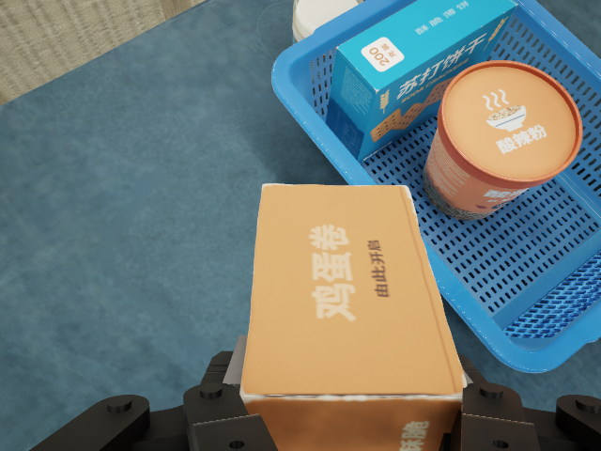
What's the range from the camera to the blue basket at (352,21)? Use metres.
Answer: Looks like 0.490 m.
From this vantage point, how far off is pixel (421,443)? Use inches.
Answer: 4.9 in or so.
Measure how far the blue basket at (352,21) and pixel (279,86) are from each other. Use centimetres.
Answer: My estimate is 10.3 cm.
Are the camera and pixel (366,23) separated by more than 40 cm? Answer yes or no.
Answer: Yes
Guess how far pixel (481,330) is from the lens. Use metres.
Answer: The depth is 0.388 m.
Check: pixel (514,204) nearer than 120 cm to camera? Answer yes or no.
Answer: Yes
